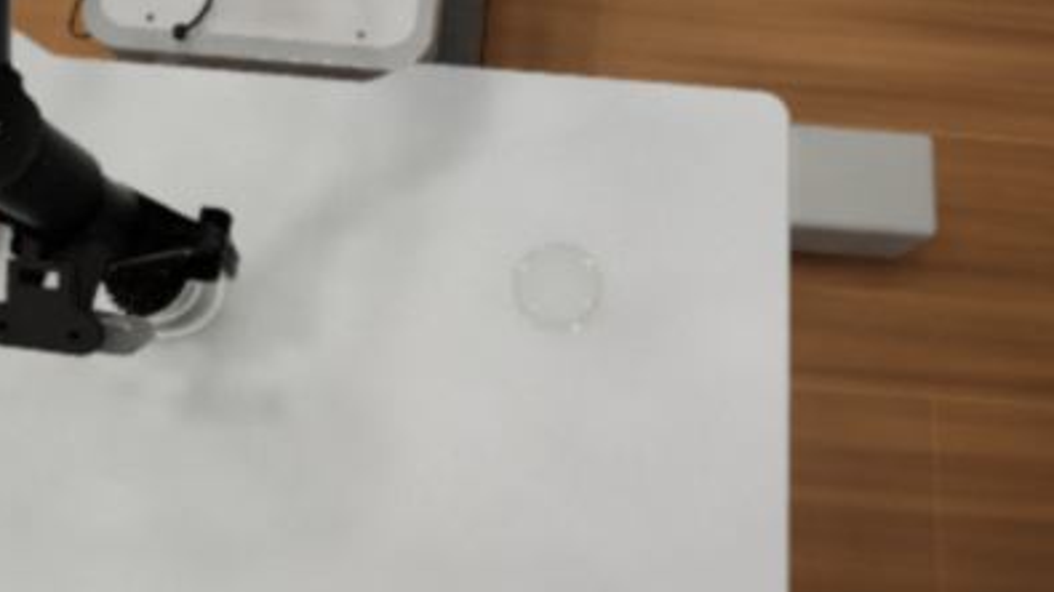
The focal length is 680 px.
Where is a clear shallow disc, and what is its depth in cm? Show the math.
Location: (567, 302)
Edges: (512, 288), (605, 288)
Size in pixels = 605 - 512 = 93 px
Physical size ≈ 8.9 cm
Depth = focal length · physical size / size in pixels = 680 · 8.9 / 93 = 65.1 cm
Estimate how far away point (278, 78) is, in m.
0.70
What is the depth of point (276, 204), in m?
0.67
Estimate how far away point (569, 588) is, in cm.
61.5
